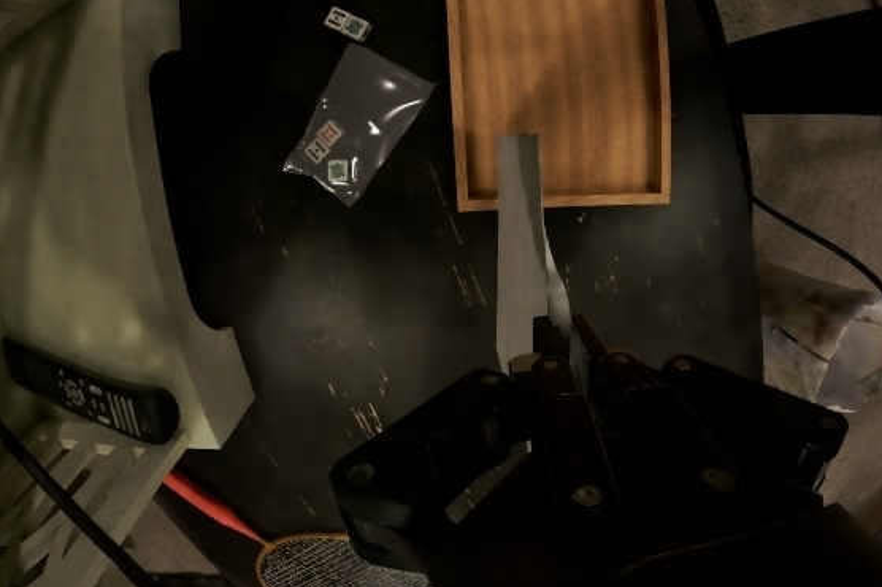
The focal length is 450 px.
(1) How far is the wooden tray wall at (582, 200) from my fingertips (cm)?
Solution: Around 18.6 centimeters
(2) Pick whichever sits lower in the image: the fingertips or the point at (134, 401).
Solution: The point at (134, 401)
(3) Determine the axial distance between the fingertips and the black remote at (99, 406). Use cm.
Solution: Around 7.8 centimeters
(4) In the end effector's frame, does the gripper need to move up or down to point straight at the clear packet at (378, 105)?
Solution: Up
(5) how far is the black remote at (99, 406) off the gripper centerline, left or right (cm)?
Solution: 35.2 centimeters left
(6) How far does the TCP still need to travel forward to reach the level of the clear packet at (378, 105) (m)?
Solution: Around 0.181 meters
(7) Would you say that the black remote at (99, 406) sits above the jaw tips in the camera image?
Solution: No
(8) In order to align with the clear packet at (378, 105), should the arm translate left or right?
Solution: Left
